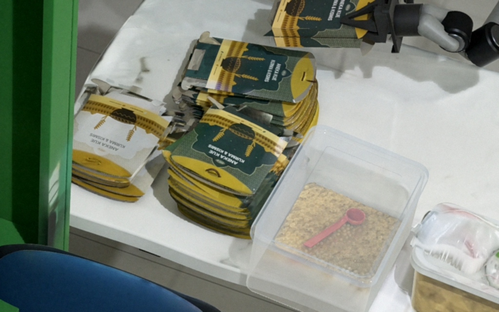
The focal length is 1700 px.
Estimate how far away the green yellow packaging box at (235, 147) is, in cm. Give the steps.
True span ~ 15.4 cm
Opposite edges: (197, 124), (270, 169)
Apparent span = sqrt((270 - 197)**2 + (169 - 124)**2) = 86 px
Distance = focal length * true span / apparent span = 1700 * 15.4 / 86 = 304.4 cm
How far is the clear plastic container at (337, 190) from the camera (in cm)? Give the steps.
True span ~ 22.1 cm
Opposite edges: (281, 175), (400, 234)
Apparent span = sqrt((400 - 281)**2 + (234 - 175)**2) = 133 px
Distance = focal length * true span / apparent span = 1700 * 22.1 / 133 = 282.5 cm
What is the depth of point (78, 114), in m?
3.014
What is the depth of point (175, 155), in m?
2.848
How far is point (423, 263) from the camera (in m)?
2.731
